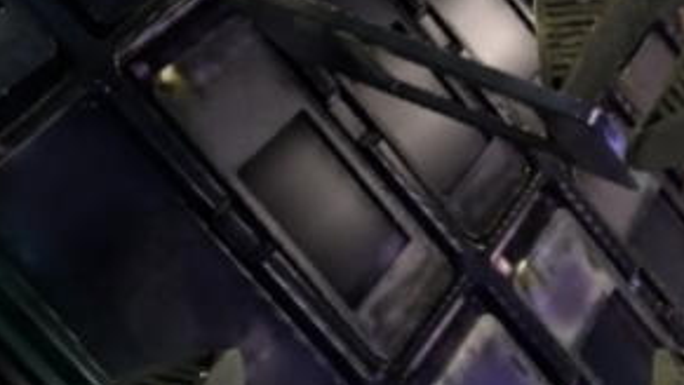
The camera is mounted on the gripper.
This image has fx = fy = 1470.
| depth order the point at (226,196) vs the point at (612,311) - farther | the point at (612,311) |
| viewer distance to the point at (290,282) | 424 millimetres |
| the point at (170,170) camera depth | 416 millimetres |
| distance camera to the point at (257,346) | 416 millimetres |
| point-to-point distance the point at (612,311)–the point at (226,196) | 172 millimetres |
| depth reading for the point at (311,139) | 464 millimetres |
